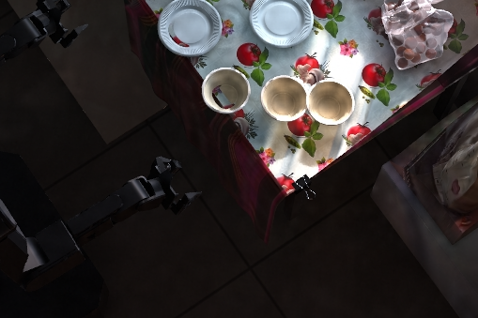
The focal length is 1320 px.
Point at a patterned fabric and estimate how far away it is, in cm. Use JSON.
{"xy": [449, 135], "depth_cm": 388.4}
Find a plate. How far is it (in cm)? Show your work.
Location: (202, 21)
Edges: (158, 28), (221, 28)
Span in pixels = 221 - 158 = 63 px
True span ~ 18.1 cm
Depth = focal length * true span / span in pixels = 1320 * 18.1 / 63 = 379.2 cm
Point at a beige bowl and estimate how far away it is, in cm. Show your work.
Location: (289, 96)
Edges: (260, 98), (306, 98)
Span in pixels = 306 - 260 = 46 px
True span ~ 13.2 cm
Depth = focal length * true span / span in pixels = 1320 * 13.2 / 46 = 378.8 cm
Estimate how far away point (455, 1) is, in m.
3.83
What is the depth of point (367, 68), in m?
3.77
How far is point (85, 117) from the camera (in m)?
4.43
